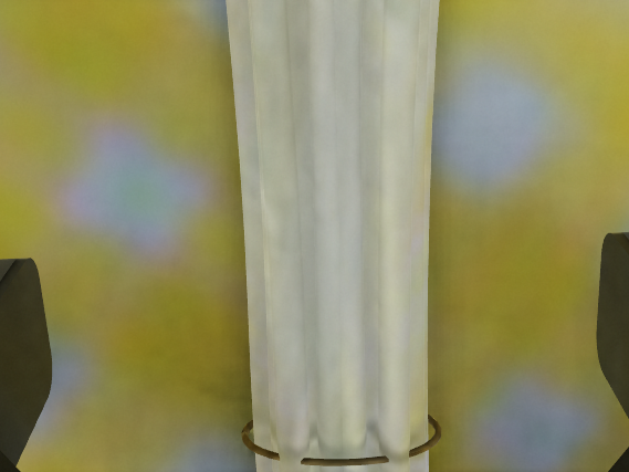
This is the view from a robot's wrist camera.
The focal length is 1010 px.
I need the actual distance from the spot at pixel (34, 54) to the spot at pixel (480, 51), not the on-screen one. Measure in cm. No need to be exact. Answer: 9 centimetres.
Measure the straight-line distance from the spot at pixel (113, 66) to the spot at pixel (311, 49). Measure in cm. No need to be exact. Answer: 5 centimetres.
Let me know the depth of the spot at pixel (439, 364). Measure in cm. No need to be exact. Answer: 23 centimetres.
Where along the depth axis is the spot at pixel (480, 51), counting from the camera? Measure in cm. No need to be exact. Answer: 20 centimetres.
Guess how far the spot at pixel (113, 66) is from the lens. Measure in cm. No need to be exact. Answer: 20 centimetres.
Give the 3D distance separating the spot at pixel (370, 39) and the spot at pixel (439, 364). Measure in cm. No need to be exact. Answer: 8 centimetres.
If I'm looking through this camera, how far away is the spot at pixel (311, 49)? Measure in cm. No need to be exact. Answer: 18 centimetres.
